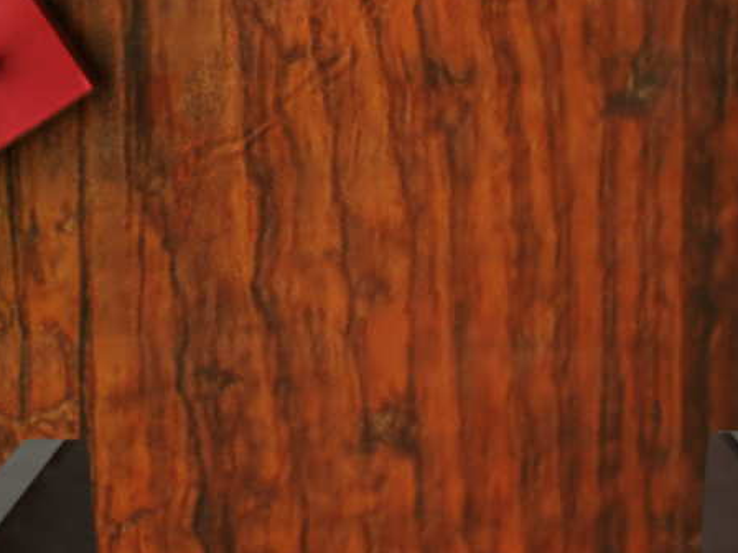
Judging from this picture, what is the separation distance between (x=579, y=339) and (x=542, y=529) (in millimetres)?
89

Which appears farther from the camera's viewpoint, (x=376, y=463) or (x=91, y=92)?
(x=376, y=463)

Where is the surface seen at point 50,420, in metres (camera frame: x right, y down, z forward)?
(-0.138, 0.063, 0.492)

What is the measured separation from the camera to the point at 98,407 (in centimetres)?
48.9

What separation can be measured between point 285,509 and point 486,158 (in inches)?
7.04

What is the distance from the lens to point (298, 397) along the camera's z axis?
48.5cm

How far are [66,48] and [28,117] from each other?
32mm

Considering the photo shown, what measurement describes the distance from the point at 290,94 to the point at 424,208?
7.1cm

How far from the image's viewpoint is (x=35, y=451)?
0.138 metres

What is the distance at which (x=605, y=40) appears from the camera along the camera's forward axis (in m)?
0.445

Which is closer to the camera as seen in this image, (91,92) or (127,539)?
(91,92)

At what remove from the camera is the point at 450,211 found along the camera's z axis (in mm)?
464

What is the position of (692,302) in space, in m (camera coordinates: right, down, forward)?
(0.138, 0.011, 0.468)

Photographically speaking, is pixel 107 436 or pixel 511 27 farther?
pixel 107 436

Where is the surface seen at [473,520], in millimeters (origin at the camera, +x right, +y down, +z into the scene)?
(47, 109, 496)

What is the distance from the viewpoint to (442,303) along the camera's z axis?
1.553 ft

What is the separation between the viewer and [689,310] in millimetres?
469

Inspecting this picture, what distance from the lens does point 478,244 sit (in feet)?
1.531

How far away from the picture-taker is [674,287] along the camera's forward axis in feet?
1.533

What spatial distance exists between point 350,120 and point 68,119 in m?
0.114

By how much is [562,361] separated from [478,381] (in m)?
0.037
